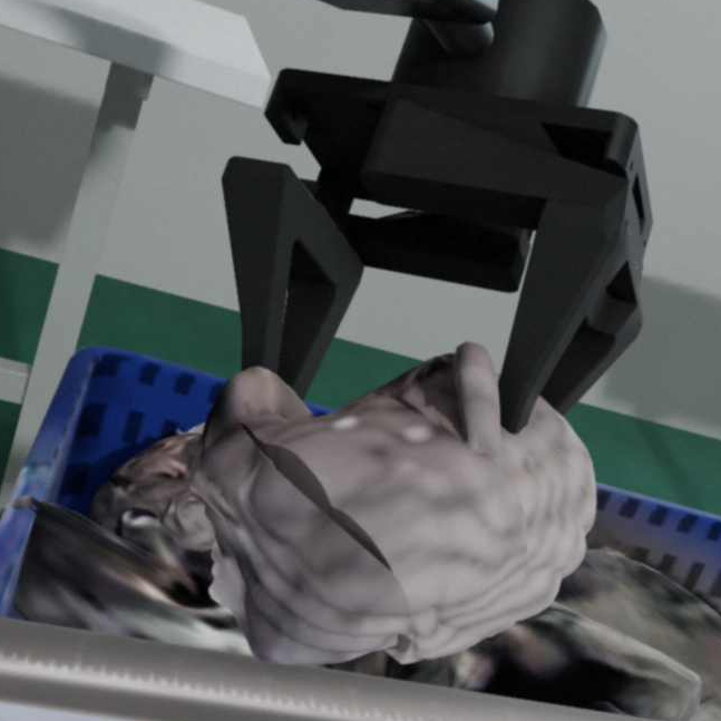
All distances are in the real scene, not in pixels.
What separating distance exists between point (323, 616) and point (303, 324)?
0.103 metres

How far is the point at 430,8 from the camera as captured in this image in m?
0.255

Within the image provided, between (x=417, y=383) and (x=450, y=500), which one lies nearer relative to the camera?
(x=450, y=500)

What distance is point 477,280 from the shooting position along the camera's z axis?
1.165 feet

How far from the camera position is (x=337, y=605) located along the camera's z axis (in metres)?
0.270

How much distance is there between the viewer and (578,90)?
327 mm

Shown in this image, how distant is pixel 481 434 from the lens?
10.95 inches

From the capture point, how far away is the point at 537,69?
1.039 feet

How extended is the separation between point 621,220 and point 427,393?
2.53 inches

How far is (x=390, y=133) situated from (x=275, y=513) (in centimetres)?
10.3

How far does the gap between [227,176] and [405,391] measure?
7.6 cm

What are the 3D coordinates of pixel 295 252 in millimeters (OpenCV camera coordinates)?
(-18, -31, 337)

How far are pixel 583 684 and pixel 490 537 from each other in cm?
38.2

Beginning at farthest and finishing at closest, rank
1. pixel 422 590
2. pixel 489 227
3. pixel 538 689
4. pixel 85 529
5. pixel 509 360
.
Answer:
pixel 85 529 → pixel 538 689 → pixel 489 227 → pixel 509 360 → pixel 422 590

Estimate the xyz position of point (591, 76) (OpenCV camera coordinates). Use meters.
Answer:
(0.066, -0.081, 0.334)

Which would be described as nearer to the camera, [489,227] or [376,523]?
[376,523]

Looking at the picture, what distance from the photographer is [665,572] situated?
3.053 feet

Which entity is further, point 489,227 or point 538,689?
point 538,689

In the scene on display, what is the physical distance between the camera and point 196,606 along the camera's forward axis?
75.7cm

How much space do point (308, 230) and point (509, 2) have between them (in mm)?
83

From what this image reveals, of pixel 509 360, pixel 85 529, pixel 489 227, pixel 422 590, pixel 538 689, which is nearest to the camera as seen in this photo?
pixel 422 590

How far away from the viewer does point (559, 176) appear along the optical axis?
0.292 metres

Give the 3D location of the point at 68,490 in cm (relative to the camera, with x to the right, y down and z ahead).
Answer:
(-20.9, 9.4, 86.4)
